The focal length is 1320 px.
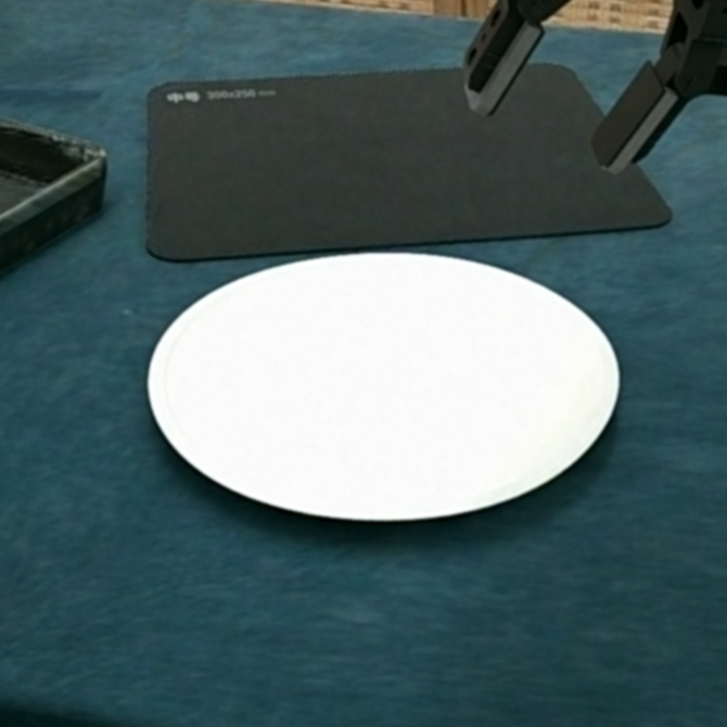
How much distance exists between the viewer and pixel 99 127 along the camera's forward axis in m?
0.85

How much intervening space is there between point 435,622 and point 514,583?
37 millimetres

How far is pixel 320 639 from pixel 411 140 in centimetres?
42.4

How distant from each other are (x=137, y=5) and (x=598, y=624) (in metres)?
0.72

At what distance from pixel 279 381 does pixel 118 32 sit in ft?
1.58

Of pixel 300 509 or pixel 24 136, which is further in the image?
pixel 24 136

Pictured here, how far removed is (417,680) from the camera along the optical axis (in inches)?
18.44

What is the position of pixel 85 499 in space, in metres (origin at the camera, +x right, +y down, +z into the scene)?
(-0.114, 0.056, 0.551)

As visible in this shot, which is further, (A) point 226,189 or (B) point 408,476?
(A) point 226,189

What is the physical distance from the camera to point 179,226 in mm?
739

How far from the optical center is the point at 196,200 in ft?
2.51

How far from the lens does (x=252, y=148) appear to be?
0.82 meters

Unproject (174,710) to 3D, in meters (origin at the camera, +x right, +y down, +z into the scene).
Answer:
(-0.064, 0.118, 0.460)

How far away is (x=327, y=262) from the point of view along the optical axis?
67.7cm

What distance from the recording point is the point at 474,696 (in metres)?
0.46

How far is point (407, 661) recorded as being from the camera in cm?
47.6

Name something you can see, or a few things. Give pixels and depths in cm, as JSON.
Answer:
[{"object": "white plate", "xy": [432, 361], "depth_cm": 62.9}]

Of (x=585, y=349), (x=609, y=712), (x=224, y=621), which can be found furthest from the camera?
(x=585, y=349)
